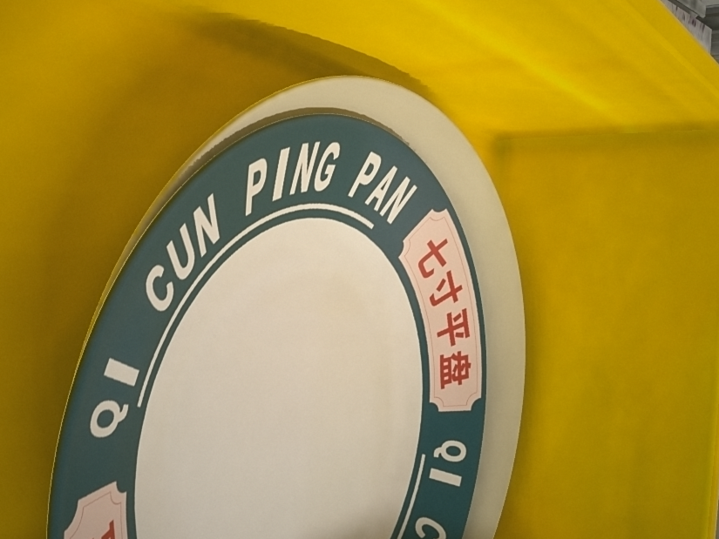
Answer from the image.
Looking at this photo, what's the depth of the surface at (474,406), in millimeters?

I'd say 288 mm.

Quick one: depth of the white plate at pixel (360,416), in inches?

It's about 9.8 in away.

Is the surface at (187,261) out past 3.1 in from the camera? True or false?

True

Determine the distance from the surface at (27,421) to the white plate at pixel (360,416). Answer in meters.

Approximately 0.109 m.

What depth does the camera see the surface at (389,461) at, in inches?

About 10.4 in.

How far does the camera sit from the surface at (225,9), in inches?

Approximately 7.7 in.

